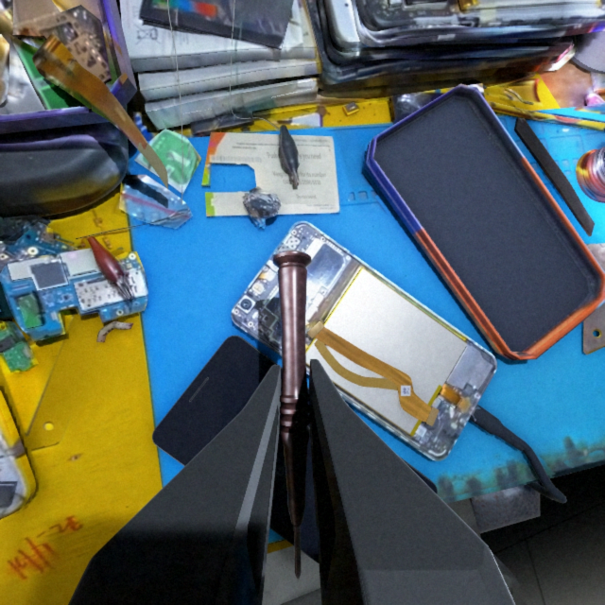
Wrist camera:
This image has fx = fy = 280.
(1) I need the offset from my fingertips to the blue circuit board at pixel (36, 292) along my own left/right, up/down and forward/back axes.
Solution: 0.141 m left / 0.009 m up / 0.052 m forward
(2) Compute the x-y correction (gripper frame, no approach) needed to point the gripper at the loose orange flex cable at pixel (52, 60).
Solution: 0.109 m left / 0.112 m up
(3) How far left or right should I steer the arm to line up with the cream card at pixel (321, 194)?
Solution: 0.016 m right
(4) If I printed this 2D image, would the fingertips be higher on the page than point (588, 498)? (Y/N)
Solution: Y
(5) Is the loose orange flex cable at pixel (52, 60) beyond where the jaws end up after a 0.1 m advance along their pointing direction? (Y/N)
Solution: N
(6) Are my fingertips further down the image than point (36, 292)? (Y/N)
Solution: Y
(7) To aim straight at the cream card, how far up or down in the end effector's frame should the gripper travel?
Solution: 0.049 m up
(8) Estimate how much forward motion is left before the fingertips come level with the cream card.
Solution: 0.110 m
